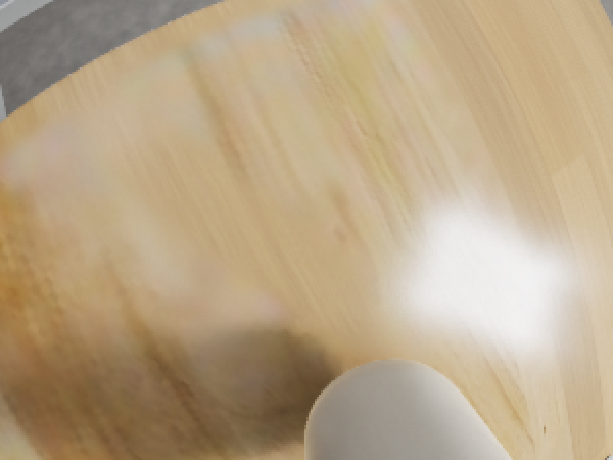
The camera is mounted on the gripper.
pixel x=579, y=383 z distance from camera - 235 millimeters
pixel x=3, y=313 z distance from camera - 158 millimeters
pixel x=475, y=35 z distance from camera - 220 millimeters
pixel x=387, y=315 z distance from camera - 201 millimeters
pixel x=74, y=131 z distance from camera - 170 millimeters
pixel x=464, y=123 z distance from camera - 215 millimeters
